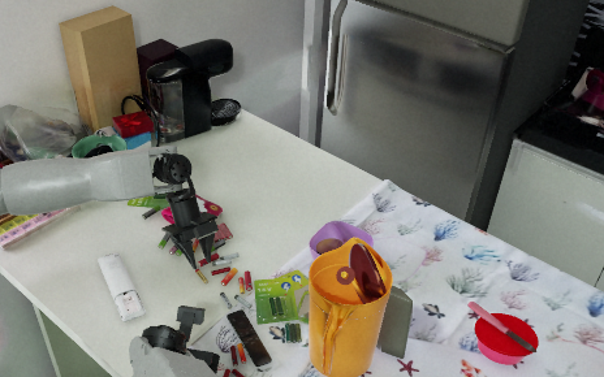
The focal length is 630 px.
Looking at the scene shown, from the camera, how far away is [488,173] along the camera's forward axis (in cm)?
234.5

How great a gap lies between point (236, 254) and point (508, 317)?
0.598 metres

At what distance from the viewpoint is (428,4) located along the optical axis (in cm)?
201.8

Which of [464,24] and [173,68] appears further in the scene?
[464,24]

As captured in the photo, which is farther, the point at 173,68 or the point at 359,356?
the point at 173,68

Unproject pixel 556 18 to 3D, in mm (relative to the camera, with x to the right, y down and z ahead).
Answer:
(871, -581, 2172)

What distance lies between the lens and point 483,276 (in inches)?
56.10

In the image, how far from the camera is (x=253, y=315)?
1311 millimetres

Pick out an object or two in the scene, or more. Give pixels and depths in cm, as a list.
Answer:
- orange jug [350, 268]: 108.8 cm
- light brown box [103, 48]: 165.1 cm
- coffee machine [193, 77]: 171.0 cm
- milky plastic bag [31, 128]: 155.8 cm

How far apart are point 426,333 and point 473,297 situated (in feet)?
0.515

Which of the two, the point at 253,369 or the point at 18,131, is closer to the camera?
the point at 253,369

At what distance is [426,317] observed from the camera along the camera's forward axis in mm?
1323

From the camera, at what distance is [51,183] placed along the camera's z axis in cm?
120.3

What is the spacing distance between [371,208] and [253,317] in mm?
456

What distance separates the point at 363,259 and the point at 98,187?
533 millimetres

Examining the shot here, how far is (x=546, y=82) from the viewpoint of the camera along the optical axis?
2.412 meters

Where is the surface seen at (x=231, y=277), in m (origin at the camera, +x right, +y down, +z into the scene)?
(-0.154, 0.194, 1.378)

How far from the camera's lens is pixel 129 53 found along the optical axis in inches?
67.86
